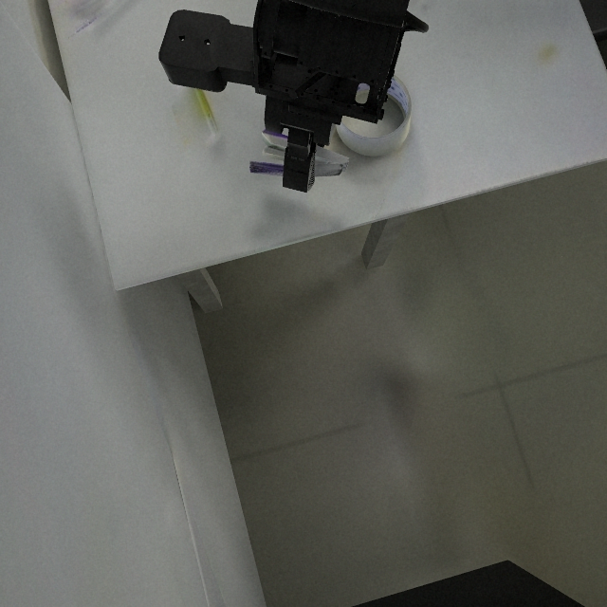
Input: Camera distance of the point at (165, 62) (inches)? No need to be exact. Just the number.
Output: 20
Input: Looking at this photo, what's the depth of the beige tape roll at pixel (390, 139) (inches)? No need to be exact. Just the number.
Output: 29
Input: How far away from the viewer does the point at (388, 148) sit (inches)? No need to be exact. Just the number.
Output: 30
